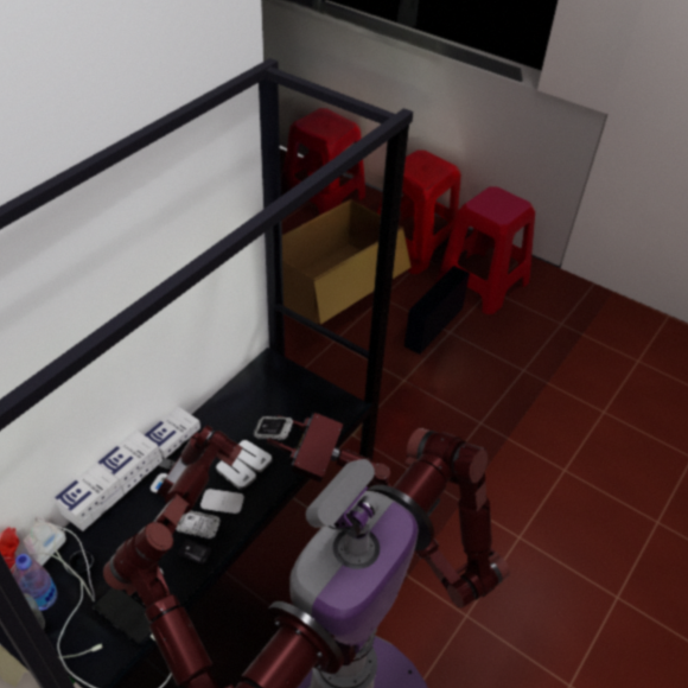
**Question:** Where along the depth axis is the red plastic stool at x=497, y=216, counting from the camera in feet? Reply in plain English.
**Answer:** Somewhere near 11.9 ft.

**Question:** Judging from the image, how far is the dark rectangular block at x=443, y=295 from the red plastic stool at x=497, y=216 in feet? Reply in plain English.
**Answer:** The distance is about 1.5 ft.

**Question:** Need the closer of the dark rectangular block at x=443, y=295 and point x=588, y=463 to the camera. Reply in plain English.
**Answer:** Point x=588, y=463.

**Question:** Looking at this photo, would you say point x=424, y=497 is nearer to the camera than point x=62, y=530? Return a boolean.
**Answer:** true

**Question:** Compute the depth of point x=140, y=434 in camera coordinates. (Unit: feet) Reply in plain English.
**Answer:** 6.9 ft from the camera.

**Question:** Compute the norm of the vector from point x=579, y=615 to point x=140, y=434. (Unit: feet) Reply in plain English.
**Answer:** I get 5.6 ft.

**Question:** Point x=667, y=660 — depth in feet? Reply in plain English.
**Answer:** It's about 8.7 ft away.

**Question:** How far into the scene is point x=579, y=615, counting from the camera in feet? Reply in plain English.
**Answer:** It's about 9.0 ft away.

